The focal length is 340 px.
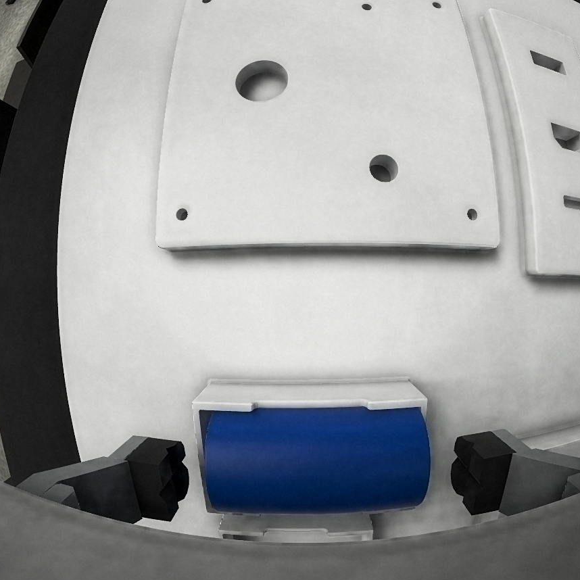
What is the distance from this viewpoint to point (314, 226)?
0.320 feet

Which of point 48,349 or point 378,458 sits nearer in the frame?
point 378,458

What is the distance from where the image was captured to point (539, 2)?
9.8cm

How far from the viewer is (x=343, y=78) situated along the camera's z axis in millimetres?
96

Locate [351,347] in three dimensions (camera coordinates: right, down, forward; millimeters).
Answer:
(20, 18, 106)

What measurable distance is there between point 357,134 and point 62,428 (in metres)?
0.16

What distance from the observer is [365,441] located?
7.8 centimetres

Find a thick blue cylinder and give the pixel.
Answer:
(245,479)

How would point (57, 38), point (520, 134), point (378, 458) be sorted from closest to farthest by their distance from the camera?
1. point (378, 458)
2. point (520, 134)
3. point (57, 38)

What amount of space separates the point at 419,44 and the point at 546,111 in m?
0.06

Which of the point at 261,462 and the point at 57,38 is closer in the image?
the point at 261,462

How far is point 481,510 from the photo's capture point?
6.4cm

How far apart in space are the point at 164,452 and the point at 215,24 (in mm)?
140

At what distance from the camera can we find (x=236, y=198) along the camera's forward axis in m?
0.10

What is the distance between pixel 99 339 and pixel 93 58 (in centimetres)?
12.0

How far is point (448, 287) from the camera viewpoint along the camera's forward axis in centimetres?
10.4

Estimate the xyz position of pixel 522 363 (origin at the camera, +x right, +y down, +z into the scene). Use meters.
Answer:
(0.085, 0.027, 0.103)

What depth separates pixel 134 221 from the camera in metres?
0.11
